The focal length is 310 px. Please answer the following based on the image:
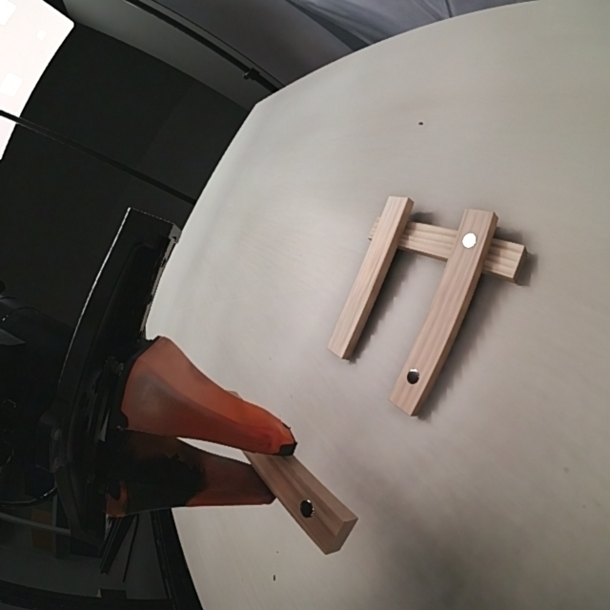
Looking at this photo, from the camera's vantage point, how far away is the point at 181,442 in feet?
0.437

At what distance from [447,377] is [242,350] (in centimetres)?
21.3

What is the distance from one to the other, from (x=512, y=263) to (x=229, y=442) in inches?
5.72

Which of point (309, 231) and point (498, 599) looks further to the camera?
point (309, 231)

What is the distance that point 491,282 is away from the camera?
13.8cm

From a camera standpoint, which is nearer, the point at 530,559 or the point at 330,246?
the point at 530,559

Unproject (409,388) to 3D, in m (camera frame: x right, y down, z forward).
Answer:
(0.052, 0.042, 0.147)

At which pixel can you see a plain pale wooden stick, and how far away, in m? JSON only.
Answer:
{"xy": [401, 210], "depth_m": 0.181}

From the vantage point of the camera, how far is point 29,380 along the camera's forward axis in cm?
7.6

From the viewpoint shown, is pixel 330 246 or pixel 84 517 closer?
pixel 84 517

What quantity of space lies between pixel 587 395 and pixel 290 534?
194 mm

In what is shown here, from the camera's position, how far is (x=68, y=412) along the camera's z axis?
78 millimetres

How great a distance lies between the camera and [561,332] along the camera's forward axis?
0.338 feet

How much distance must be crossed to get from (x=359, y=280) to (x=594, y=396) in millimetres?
148

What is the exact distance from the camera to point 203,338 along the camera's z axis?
40.2 centimetres

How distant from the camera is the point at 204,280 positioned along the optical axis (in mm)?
484

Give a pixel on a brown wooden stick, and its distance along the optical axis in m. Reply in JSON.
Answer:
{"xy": [315, 512], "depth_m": 0.097}

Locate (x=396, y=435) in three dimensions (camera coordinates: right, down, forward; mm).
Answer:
(48, 68, 151)

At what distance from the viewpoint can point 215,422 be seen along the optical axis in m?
0.104
